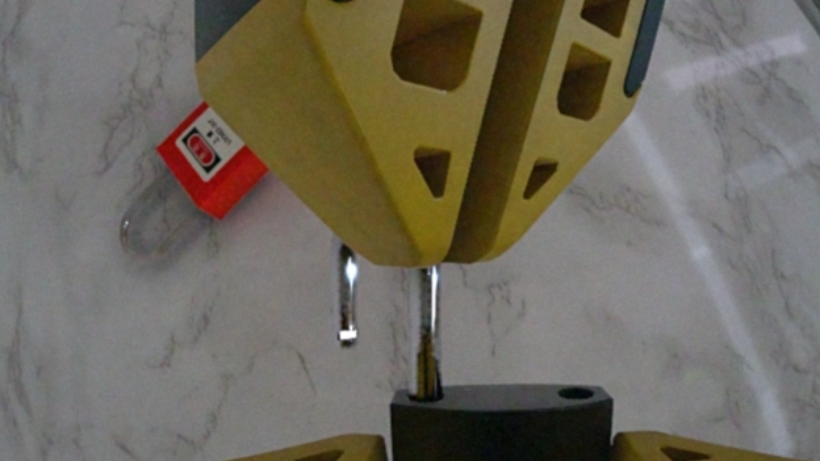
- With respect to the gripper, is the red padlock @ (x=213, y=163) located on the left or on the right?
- Left.
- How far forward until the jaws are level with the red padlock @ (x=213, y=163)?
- Roughly 11.9 centimeters.
